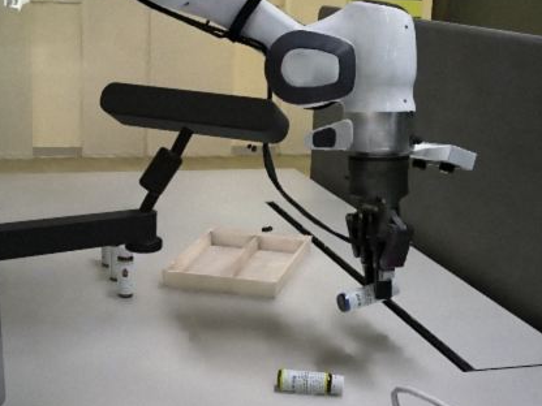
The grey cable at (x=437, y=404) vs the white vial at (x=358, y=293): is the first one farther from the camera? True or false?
false
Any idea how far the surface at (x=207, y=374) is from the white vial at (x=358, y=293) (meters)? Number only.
0.21
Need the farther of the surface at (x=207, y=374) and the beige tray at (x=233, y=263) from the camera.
beige tray at (x=233, y=263)
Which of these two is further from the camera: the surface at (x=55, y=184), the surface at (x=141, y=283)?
surface at (x=55, y=184)
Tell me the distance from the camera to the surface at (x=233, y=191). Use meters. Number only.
2.20
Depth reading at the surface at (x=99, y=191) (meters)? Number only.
2.15
